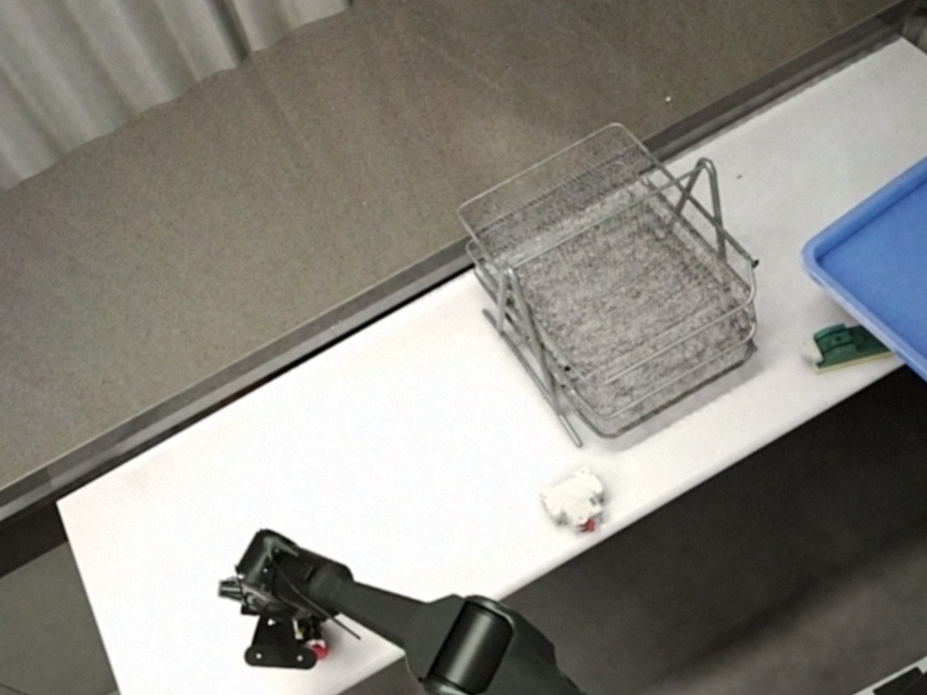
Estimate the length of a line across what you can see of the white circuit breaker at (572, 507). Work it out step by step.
Actual size ≈ 8.0 cm
Endpoints: (550, 519), (604, 491)
Size in the image = sqrt((604 - 550)^2 + (519 - 491)^2) = 61 px
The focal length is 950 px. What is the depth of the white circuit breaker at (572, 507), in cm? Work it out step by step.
Distance from the camera = focal length * actual size / size in the image = 950 * 8.0 / 61 = 124.6 cm
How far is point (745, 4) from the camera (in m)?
1.515
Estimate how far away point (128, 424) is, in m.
1.397
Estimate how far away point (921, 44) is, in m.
1.574
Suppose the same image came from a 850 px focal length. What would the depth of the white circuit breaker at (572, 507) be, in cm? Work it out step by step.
Distance from the camera = focal length * actual size / size in the image = 850 * 8.0 / 61 = 111.5 cm
